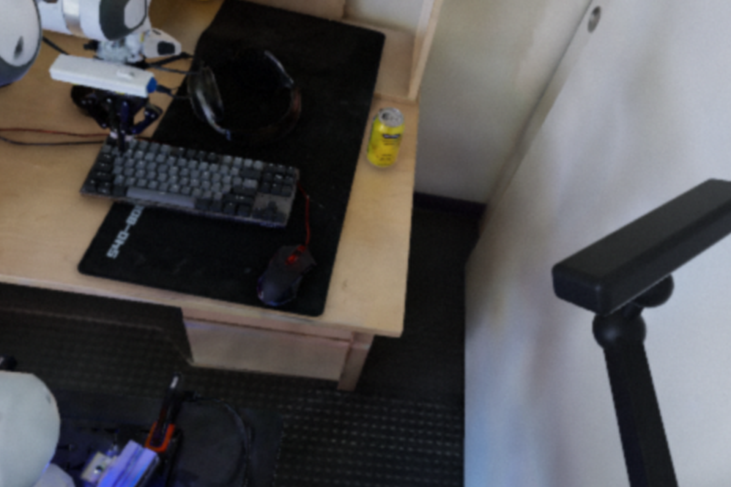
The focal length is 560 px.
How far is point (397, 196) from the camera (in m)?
1.149
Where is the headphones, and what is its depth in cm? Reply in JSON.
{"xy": [251, 63], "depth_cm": 115.9}
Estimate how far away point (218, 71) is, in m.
1.247
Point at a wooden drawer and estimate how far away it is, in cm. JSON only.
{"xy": [241, 350], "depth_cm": 145.1}
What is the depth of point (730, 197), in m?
0.372
